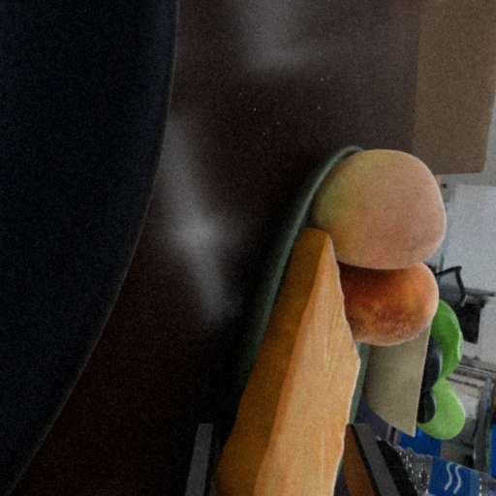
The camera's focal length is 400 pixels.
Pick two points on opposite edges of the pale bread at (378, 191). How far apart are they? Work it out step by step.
Actual size ≈ 6.3 cm
Edge pixels: (378, 149), (378, 269)
Apparent size = 269 − 149 = 120 px
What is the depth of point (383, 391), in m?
0.419
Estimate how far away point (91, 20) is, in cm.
7.4
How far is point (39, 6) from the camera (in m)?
0.069
